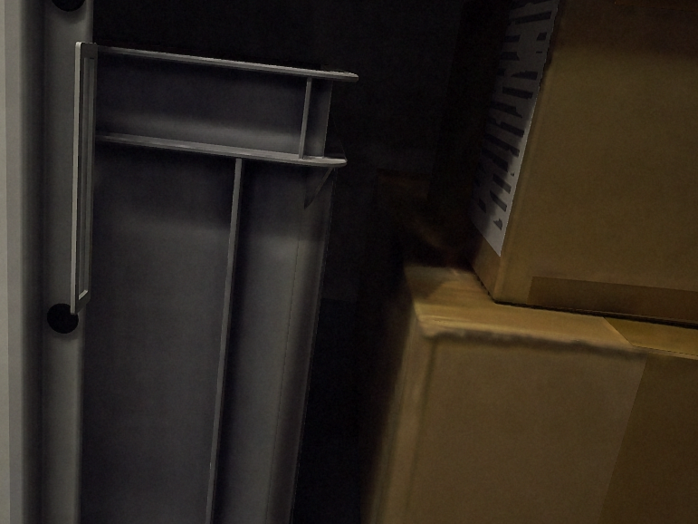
Judge whether the spot at column 110, row 198 lies more than 600 millimetres away from the camera.
A: Yes
B: No
B: No
In this image, which is closer: the spot at column 434, row 418 or the spot at column 186, row 102?
A: the spot at column 434, row 418
B: the spot at column 186, row 102
B: the spot at column 186, row 102
Depth of the spot at column 120, row 482 from the viewer?
A: 885 millimetres
B: 585 millimetres
C: 1339 millimetres
D: 387 millimetres
D: 387 millimetres
Give the 3D distance separating the spot at column 452, row 367 and the spot at column 434, row 418.
A: 33 millimetres
B: 74 millimetres
C: 22 millimetres
D: 49 millimetres
A: 33 millimetres
Say whether the spot at column 616, row 220 is located less than 900 millimetres from the camera that shot this.
A: No
B: Yes
B: Yes
What's the range from the camera to the spot at column 452, row 367?
A: 575 millimetres
B: 370 millimetres
C: 1391 millimetres
D: 895 millimetres
B: 370 millimetres
So how far away from us is the spot at column 520, row 366 in this picture?
A: 233 millimetres
B: 92 millimetres
C: 147 millimetres
D: 370 millimetres
D: 370 millimetres
